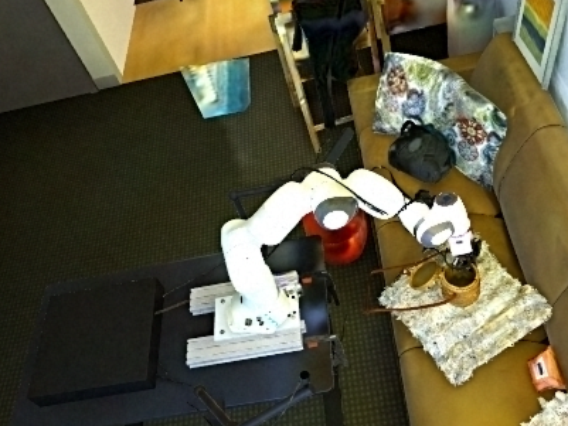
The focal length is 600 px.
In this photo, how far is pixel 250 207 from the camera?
3.433 m

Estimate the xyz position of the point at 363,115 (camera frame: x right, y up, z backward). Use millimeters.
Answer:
(387, 476, -2915)

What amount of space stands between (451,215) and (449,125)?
2.591ft

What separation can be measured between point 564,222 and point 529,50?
0.801 metres

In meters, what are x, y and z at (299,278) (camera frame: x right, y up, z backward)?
(0.056, -0.233, -2.163)

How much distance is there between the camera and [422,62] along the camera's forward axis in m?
2.545

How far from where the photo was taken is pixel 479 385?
207.0 centimetres

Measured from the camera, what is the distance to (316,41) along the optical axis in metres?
2.796

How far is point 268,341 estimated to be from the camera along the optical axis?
202.1 centimetres

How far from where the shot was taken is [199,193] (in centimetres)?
359.6

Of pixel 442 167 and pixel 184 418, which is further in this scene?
pixel 184 418

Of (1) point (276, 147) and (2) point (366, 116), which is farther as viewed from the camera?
(1) point (276, 147)

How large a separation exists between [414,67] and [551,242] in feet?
3.186

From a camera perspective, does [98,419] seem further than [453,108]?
No

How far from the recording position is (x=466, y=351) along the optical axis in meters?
2.068

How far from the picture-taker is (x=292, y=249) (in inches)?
89.54

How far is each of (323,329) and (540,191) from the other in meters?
0.909
